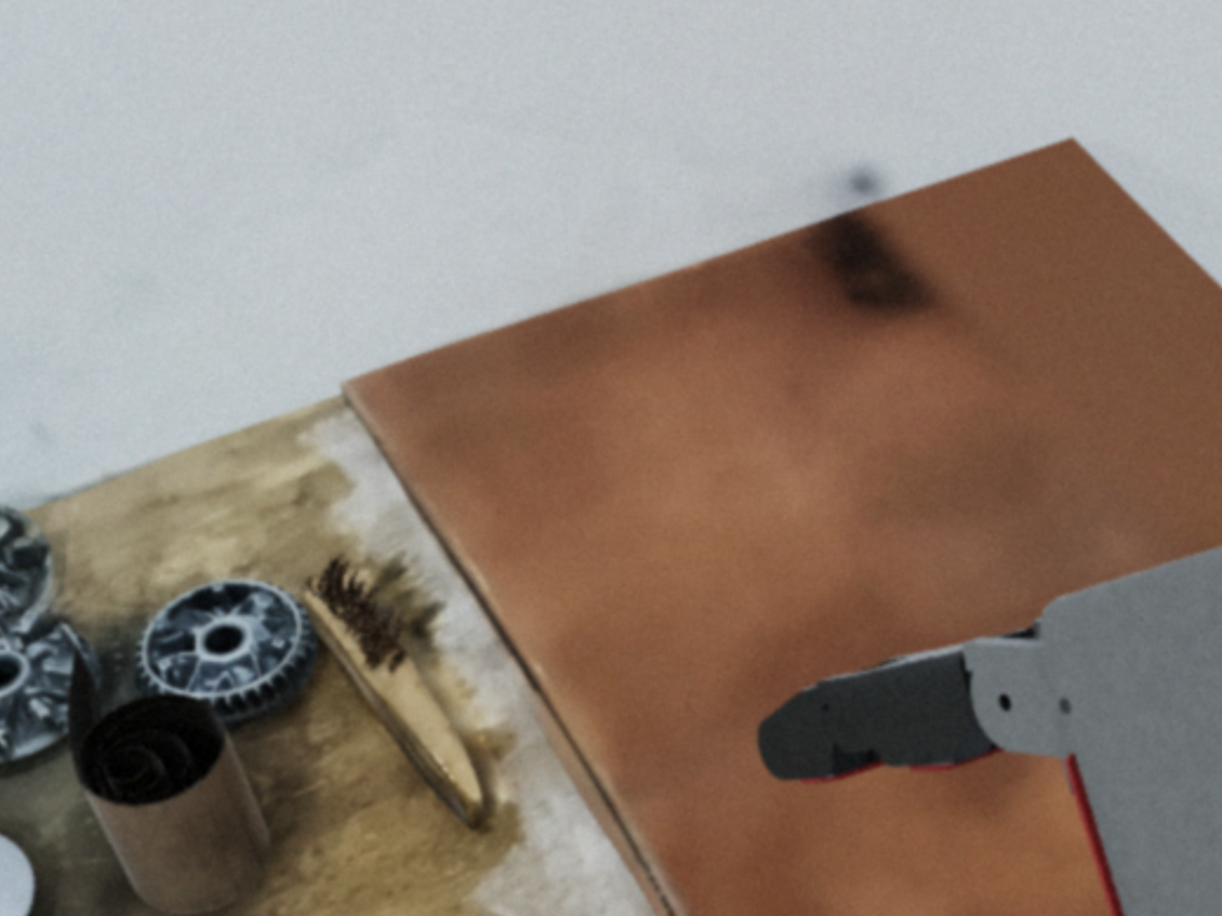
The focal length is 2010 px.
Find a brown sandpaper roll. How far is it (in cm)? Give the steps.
Pixel: (191, 797)
Opposite edges: (92, 803), (228, 735)
Span in the image = √((228 - 92)² + (803 - 735)²) = 152 px
Physical span ≈ 7.6 cm
Distance = focal length · physical span / span in the image = 2010 · 7.6 / 152 = 100.5 cm
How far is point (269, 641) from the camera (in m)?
1.208
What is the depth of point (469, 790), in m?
1.129
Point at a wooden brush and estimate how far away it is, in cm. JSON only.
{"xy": [401, 688], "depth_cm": 117.9}
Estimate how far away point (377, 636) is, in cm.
118.4
